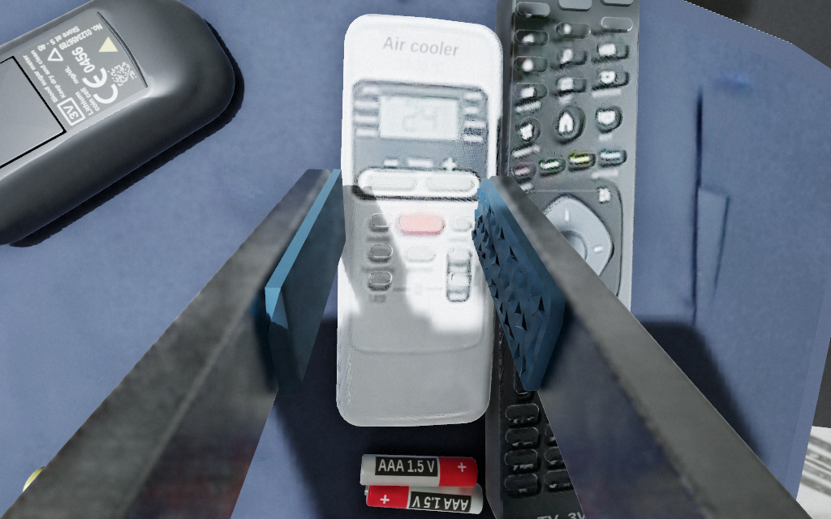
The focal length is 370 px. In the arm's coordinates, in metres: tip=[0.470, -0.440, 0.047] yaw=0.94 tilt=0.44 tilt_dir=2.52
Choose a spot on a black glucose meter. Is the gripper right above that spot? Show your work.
Black glucose meter: pixel (140, 81)
Where the gripper would land: (408, 210)
Gap right in the image ≈ -0.077 m
Gap up in the image ≈ 0.034 m
Image right, in the arm's axes = (cos(yaw), sin(yaw)) = (cos(0.94), sin(0.94)) = (0.590, 0.808)
Image up, in the arm's axes = (-sin(yaw), cos(yaw)) = (-0.808, 0.590)
Move = gap right · image right + gap up · image up = -0.077 · (0.590, 0.808) + 0.034 · (-0.808, 0.590) = (-0.073, -0.042) m
Target = tip + move = (0.470, -0.440) + (-0.073, -0.042) = (0.397, -0.482) m
Length of the move = √((-0.073)² + (-0.042)²) = 0.084 m
Lined up (within 0.02 m)? 0.084 ≥ 0.02, so no
